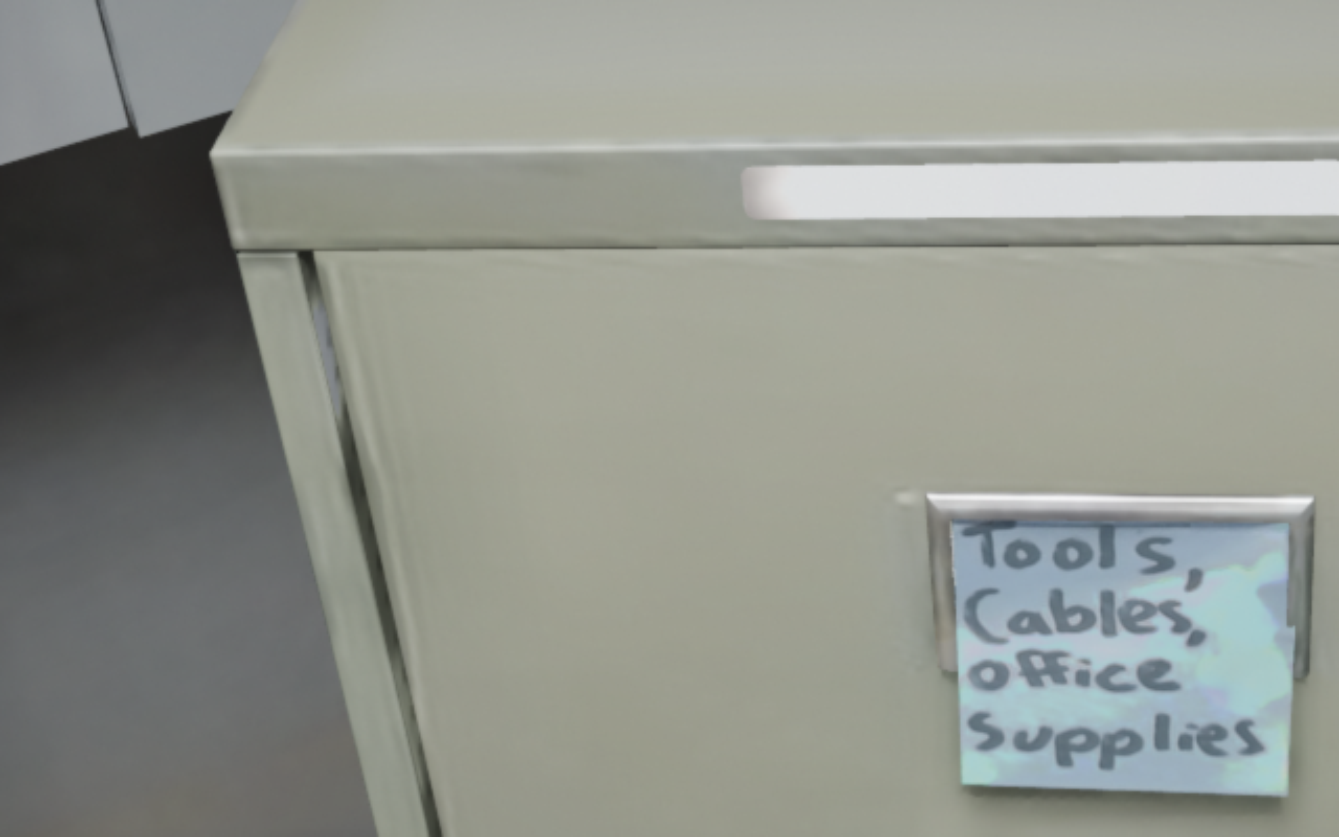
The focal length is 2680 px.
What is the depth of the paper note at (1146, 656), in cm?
61.0
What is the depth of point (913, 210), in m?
0.56
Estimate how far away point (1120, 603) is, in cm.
61.1
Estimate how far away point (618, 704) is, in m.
0.66
